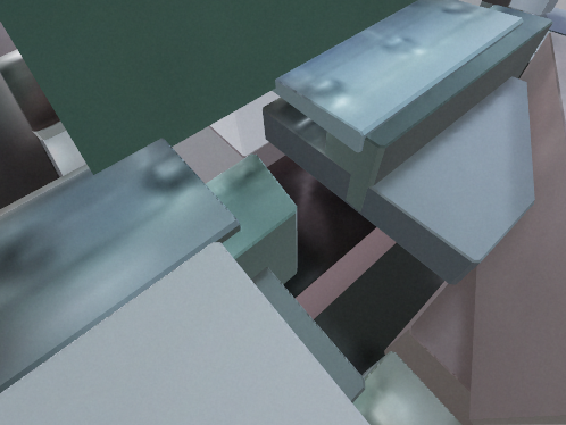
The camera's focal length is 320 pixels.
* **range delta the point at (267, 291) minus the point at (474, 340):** -46 millimetres
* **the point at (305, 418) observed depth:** 90 millimetres
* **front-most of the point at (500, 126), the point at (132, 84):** the point at (132, 84)
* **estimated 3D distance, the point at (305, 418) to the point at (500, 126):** 195 millimetres
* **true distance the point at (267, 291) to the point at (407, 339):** 134 millimetres
